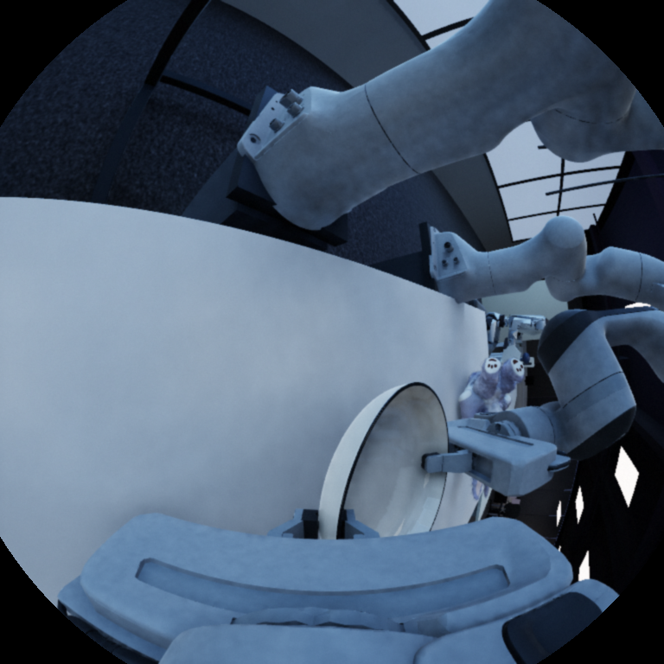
<question>The purple rabbit doll at pixel (484, 394) is how far from the camera? A rough figure will do.</question>
<answer>55 centimetres</answer>
<question>Pixel (388, 315) is how far from the camera? A rough figure will do.</question>
<answer>35 centimetres</answer>
<question>Pixel (489, 127) is how far from the camera? A rough figure will do.</question>
<answer>14 centimetres</answer>
<question>Pixel (275, 379) is how far from the camera? A rough figure will do.</question>
<answer>21 centimetres</answer>
<question>Pixel (328, 386) is how far from the camera? A rough figure will do.</question>
<answer>25 centimetres</answer>
